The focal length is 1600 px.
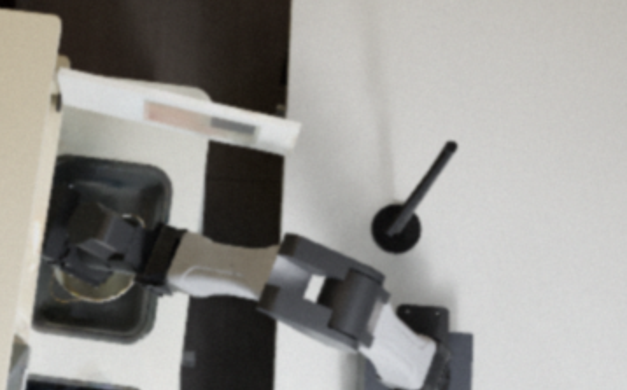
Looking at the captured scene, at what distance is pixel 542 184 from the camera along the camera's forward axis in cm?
230.2

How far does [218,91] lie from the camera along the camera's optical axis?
9.044 feet

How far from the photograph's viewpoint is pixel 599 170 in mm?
2313

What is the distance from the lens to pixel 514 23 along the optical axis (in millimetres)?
2350

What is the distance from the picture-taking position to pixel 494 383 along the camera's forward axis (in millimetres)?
2237

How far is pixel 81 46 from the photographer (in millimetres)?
2755

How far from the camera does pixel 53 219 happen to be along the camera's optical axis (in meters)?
1.936

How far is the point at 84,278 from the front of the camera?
204.7 cm

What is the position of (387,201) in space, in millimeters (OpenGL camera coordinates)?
(104, -10, -2280)

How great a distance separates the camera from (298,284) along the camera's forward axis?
1.767 meters

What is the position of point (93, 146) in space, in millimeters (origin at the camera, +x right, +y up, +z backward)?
(-296, 66, -2148)

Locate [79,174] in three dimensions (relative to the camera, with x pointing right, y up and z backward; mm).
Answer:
(-318, 28, -2169)
